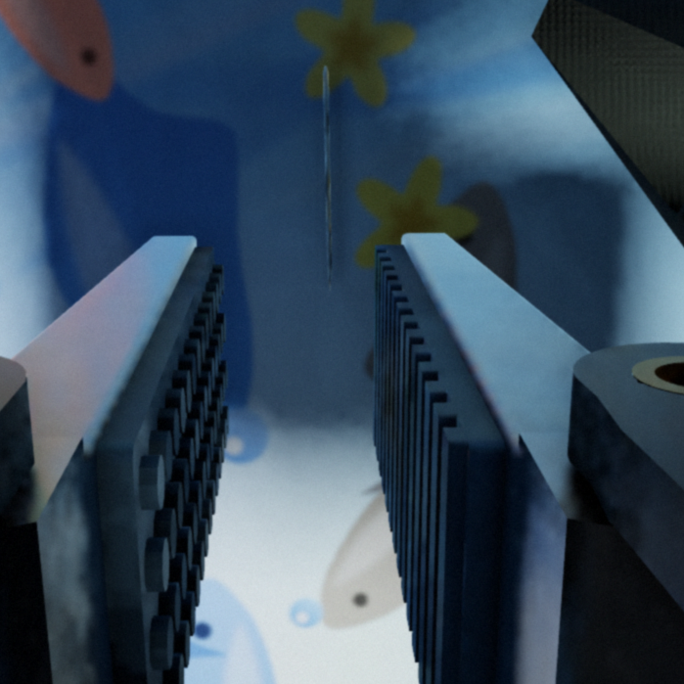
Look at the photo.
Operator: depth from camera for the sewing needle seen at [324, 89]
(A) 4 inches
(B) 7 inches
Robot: (B)
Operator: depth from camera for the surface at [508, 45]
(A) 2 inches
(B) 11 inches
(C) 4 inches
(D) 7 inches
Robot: (D)
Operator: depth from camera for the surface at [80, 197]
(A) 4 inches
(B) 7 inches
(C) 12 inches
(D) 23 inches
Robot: (B)
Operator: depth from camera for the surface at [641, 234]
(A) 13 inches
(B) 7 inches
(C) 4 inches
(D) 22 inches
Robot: (B)
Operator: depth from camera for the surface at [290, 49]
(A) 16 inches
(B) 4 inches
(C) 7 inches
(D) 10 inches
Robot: (C)
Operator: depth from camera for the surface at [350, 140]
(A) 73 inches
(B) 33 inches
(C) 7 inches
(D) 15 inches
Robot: (C)
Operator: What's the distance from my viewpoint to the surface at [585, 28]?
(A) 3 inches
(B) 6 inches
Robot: (B)
